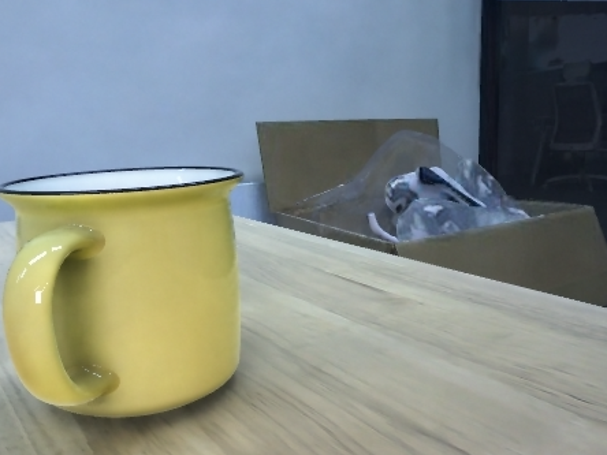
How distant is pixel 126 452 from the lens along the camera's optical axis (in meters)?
0.201

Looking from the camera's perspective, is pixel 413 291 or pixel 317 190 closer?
pixel 413 291

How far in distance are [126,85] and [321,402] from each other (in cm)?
163.6

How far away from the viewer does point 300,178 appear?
1943 mm

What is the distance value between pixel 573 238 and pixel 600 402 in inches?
63.26

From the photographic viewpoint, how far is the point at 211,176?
0.275m

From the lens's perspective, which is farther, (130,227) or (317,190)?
(317,190)

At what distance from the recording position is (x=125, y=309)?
0.209 meters

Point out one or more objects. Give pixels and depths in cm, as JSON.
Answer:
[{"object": "yellow cup", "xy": [167, 312], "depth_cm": 21.4}]

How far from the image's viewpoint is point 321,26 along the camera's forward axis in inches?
80.34

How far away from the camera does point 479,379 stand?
25.3cm

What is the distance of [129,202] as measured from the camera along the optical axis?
20.2cm

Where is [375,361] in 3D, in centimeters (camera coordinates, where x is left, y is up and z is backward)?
(-3.2, -5.9, -27.3)

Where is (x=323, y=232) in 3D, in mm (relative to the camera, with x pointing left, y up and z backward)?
(-52, -15, -1644)

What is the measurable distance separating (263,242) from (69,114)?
4.263 feet

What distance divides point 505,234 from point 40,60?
1286mm

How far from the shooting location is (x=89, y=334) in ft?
0.687

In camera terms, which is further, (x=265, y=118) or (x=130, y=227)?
(x=265, y=118)
